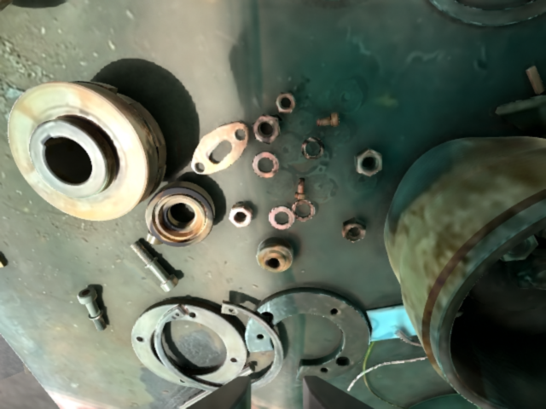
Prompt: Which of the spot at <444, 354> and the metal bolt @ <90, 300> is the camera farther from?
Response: metal bolt @ <90, 300>

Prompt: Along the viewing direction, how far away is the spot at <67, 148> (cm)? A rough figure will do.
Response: 12

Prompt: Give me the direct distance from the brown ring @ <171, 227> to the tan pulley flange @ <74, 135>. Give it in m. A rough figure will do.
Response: 0.06

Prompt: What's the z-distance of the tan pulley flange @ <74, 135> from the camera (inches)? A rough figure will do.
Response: 4

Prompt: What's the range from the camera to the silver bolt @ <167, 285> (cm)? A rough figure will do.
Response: 17

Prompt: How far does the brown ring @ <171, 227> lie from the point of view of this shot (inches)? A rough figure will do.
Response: 6

